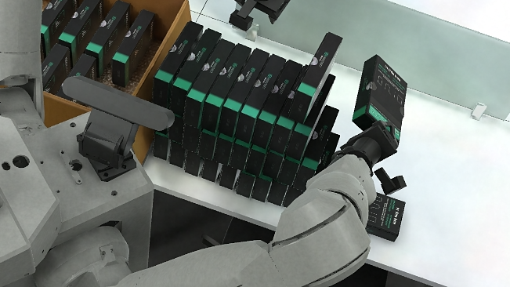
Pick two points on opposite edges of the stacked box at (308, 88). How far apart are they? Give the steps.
Actual size: about 22.4 cm
Opposite edges: (292, 119), (336, 35)
Size in the image = sqrt((336 - 292)^2 + (119 - 35)^2) = 95 px
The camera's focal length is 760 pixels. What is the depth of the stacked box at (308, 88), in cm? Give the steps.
Depth = focal length * actual size / size in the image = 760 * 22.4 / 95 = 179.2 cm
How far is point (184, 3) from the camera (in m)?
2.05
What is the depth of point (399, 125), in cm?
161.0
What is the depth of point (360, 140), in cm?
149.7
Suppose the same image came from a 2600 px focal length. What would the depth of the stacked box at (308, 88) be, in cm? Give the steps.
Depth = focal length * actual size / size in the image = 2600 * 22.4 / 95 = 613.1 cm
